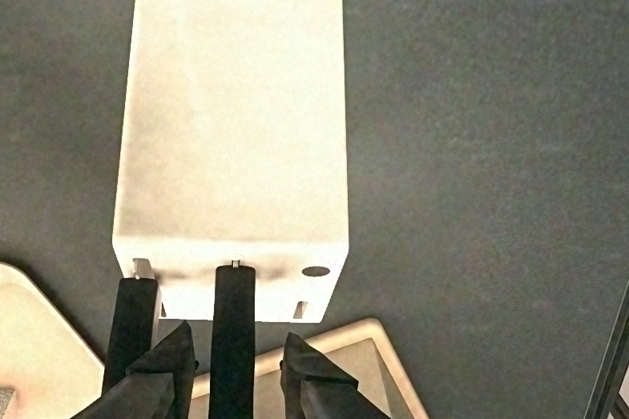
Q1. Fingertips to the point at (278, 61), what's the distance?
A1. 9.5 cm

